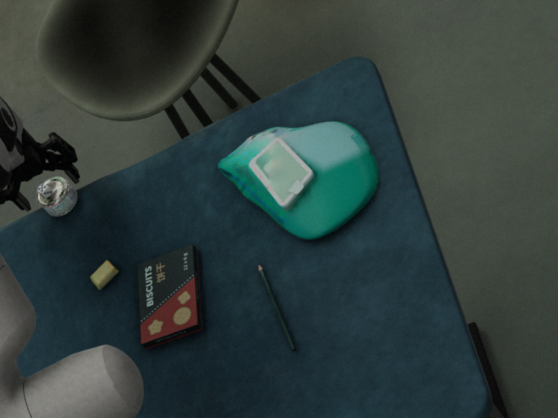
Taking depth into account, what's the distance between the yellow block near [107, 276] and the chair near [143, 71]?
0.73 meters
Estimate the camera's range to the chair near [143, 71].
3.39 meters
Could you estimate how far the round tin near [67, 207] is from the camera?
2.88 meters
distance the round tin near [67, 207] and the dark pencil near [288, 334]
0.51 meters
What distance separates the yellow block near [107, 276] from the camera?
2.76 meters
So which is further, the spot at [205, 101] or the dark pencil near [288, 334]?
the spot at [205, 101]
